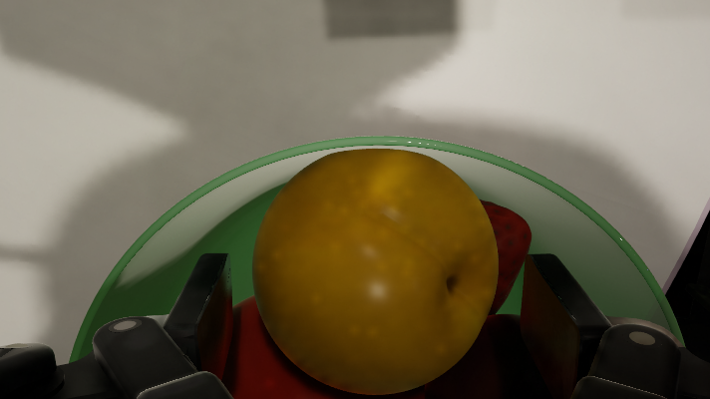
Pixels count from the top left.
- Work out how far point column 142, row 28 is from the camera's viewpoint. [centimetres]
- Roughly 21.3 centimetres from the viewpoint.
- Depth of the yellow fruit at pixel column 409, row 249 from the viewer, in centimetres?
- 13.7 centimetres.
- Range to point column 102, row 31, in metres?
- Point column 102, row 31 sits about 0.214 metres away.
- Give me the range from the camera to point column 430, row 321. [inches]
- About 5.4 inches from the camera.
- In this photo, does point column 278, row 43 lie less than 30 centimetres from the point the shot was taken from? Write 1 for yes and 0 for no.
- 1
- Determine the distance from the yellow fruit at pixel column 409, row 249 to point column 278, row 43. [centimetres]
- That's roughly 10.7 centimetres.
